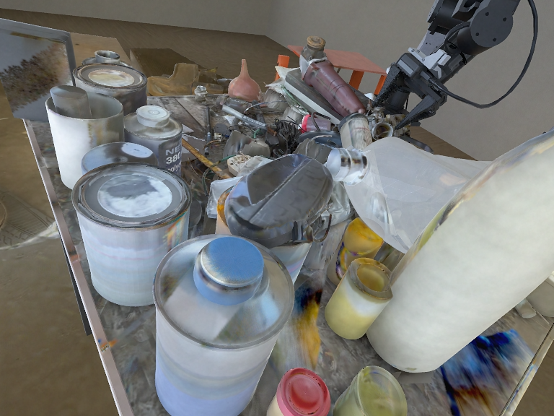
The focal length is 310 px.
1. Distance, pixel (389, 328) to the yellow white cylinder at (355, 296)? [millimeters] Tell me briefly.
The distance is about 50 mm.
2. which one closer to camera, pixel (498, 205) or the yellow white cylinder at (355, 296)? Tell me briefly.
Pixel (498, 205), it seems.
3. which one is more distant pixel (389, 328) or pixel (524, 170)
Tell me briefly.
It's pixel (389, 328).
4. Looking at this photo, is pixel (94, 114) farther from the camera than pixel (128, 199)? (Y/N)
Y.
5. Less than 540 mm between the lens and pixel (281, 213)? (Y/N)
Y.
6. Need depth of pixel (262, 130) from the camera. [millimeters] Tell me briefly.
About 715 mm.
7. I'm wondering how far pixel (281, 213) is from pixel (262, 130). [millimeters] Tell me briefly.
I'd say 467 mm.
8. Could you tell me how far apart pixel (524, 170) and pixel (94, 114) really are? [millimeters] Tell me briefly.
About 518 mm apart.
